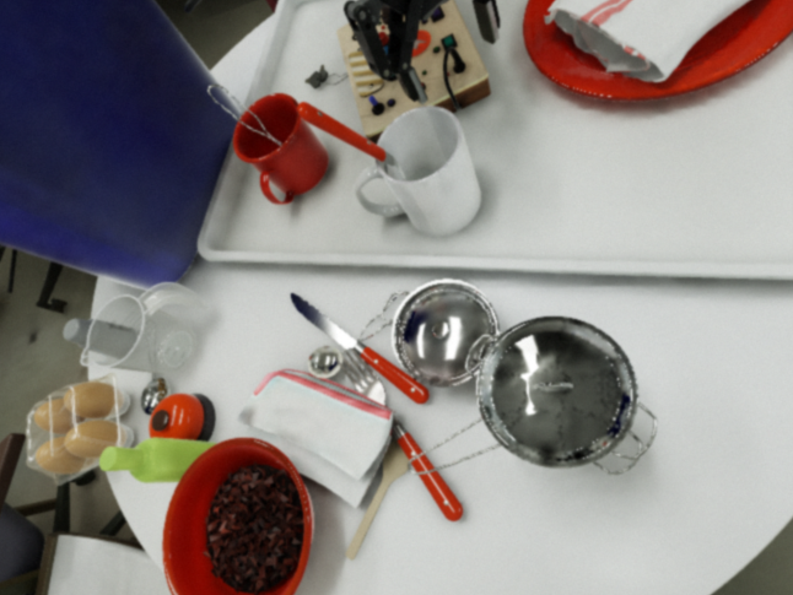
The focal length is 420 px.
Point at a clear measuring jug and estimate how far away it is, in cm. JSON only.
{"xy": [122, 324], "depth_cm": 50.0}
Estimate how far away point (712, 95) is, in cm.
38.7
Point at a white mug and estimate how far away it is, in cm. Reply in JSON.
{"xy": [425, 206], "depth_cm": 39.0}
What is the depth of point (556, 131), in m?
0.432
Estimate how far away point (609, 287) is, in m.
0.375
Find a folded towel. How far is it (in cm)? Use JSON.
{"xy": [302, 416], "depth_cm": 40.9}
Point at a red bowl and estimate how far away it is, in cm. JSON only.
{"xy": [246, 542], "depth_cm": 39.1}
